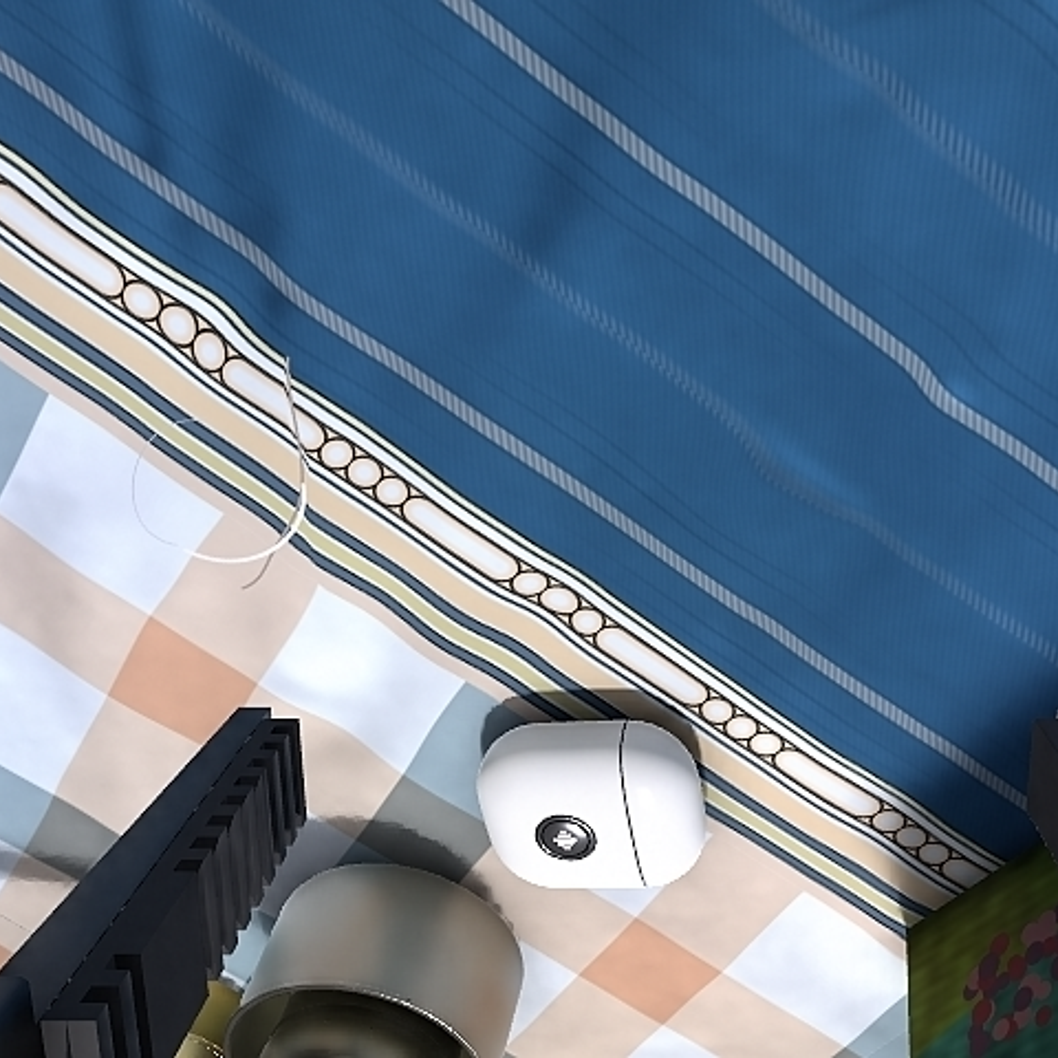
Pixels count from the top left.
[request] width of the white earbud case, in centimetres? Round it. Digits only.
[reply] 5
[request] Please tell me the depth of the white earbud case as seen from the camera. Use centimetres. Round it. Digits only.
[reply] 30
